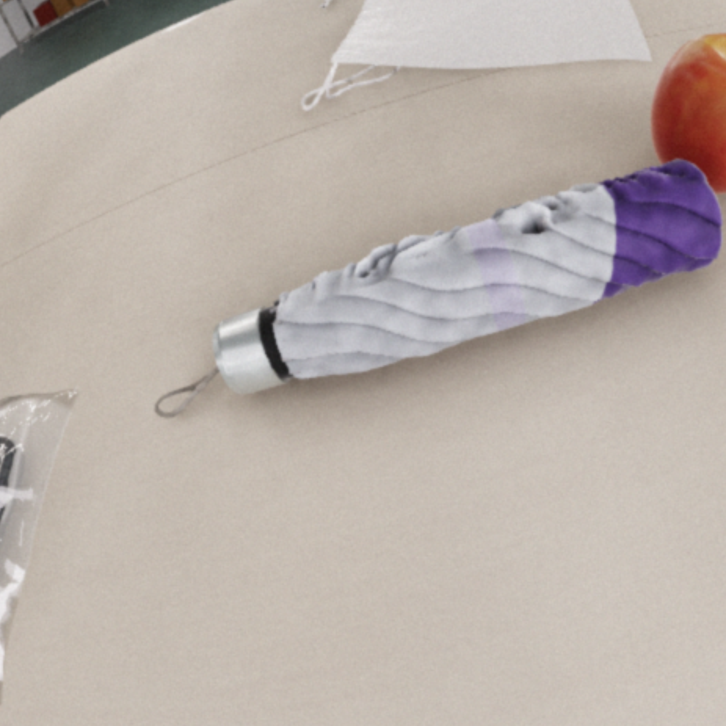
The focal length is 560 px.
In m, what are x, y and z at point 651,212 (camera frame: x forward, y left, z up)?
(0.197, -0.115, 0.060)

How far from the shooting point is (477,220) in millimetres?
281

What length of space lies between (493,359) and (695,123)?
0.468ft

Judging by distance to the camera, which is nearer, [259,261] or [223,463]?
[223,463]

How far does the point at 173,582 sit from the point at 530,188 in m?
0.266

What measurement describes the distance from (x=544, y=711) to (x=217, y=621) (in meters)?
0.131

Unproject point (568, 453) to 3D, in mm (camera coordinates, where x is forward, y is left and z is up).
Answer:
(205, -78, -37)

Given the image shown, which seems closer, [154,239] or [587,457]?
[587,457]

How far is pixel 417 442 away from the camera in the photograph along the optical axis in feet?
0.749

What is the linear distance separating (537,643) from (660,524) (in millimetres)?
63

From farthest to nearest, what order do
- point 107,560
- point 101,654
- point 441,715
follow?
1. point 107,560
2. point 101,654
3. point 441,715

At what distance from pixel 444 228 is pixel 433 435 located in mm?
116

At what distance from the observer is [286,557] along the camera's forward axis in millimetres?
220

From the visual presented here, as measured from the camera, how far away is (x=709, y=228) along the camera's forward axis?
0.194 m

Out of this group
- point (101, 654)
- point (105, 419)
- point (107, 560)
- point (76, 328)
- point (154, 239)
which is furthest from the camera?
point (154, 239)

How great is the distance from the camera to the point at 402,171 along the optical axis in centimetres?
31.9

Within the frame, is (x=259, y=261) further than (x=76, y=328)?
No

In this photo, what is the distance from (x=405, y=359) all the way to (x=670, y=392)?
11.6 cm

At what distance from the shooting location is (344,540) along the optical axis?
8.54 inches

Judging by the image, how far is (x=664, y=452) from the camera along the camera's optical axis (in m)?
0.192

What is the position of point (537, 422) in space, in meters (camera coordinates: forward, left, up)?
(0.216, -0.069, -0.025)

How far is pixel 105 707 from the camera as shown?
20.6 centimetres

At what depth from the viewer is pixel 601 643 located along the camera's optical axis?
16.6 cm
